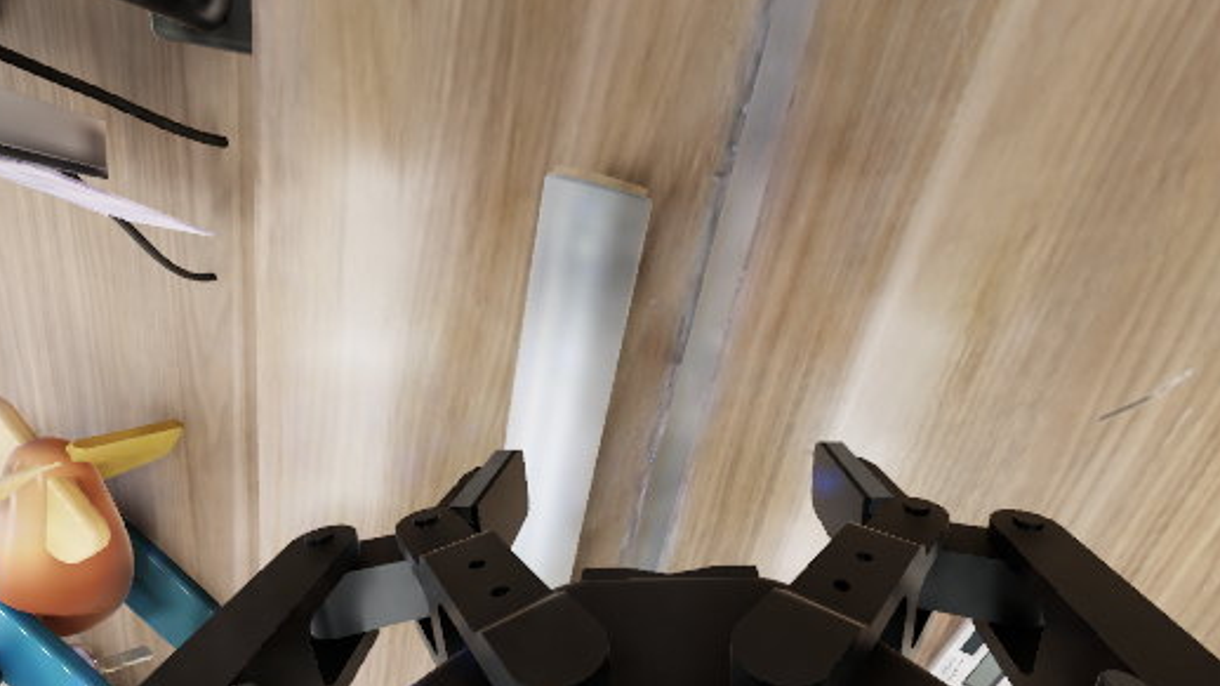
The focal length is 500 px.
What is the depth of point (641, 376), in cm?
26.3
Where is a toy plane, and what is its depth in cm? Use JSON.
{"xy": [100, 566], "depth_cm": 36.3}
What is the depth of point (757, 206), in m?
0.229
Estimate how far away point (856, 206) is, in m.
0.221
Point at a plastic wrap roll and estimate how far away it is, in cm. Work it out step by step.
Position in the image: (552, 416)
Opposite edges: (516, 368), (611, 387)
Size in the image = √((611 − 516)² + (387 − 368)²) = 97 px
True size ≈ 4.5 cm
Depth = focal length × true size ÷ size in the image = 500 × 4.5 ÷ 97 = 23.2 cm
